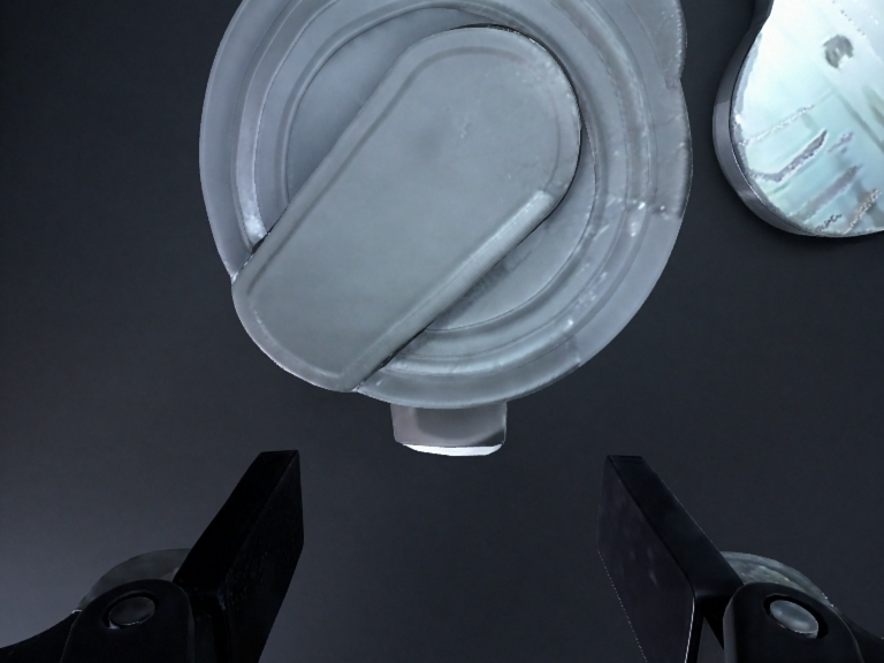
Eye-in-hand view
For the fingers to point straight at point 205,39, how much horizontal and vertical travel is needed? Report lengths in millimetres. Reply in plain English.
The lateral and vertical move bringing the gripper in line with point 205,39 is 137 mm to the left and 145 mm up.
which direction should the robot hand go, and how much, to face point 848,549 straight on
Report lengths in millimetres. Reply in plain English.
The end effector points straight at point 848,549 after shifting 286 mm to the right and 183 mm down.
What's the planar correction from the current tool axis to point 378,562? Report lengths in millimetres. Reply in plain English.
To point right at point 378,562, I need to shift 47 mm to the left and 196 mm down.
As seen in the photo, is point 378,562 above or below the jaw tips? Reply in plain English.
In the photo, point 378,562 is below the jaw tips.
